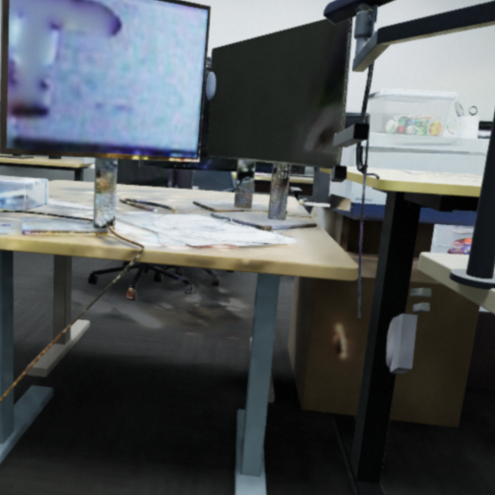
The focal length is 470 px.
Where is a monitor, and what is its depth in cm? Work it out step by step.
Location: (303, 106)
Opposite edges: (273, 229), (282, 29)
Apparent size = √((282 − 273)² + (229 − 29)²) = 200 px
Real size ≈ 51.7 cm
Depth = focal length × real size / apparent size = 470 × 51.7 / 200 = 121.5 cm
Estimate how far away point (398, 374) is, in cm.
167.2
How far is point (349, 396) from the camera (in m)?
1.705
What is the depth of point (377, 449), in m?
1.222
